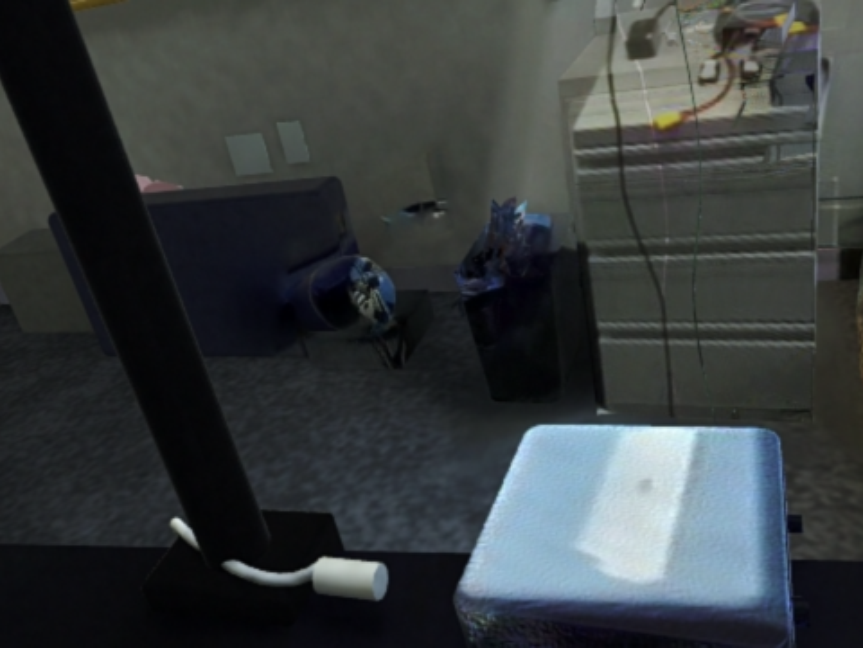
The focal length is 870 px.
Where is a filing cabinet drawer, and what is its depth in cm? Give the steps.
Pixel: (648, 134)
Edges: (569, 144), (812, 117)
Size in pixels = √((812 − 569)² + (144 − 117)²) = 244 px
Actual size ≈ 37.7 cm
Distance = focal length × actual size ÷ size in pixels = 870 × 37.7 ÷ 244 = 134.4 cm
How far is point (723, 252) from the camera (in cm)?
149.0
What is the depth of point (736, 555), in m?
0.313
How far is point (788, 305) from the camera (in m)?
1.493
